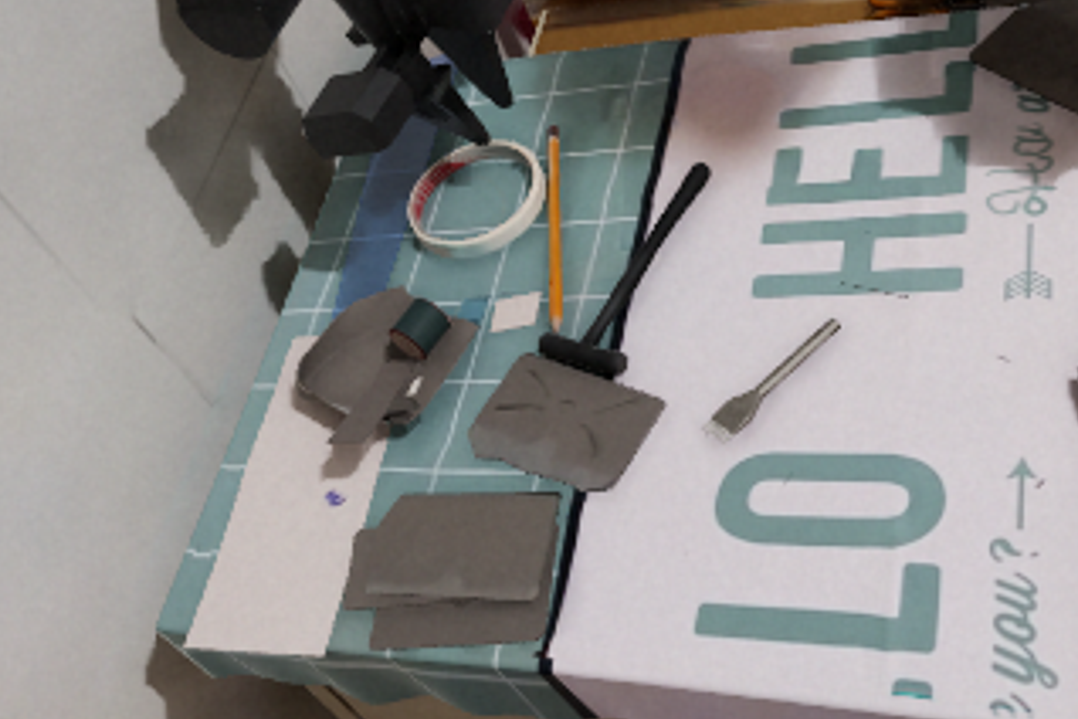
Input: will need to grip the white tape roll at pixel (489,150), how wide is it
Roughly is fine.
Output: 9 centimeters.
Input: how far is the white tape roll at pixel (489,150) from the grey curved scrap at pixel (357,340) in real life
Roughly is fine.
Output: 15 centimeters.
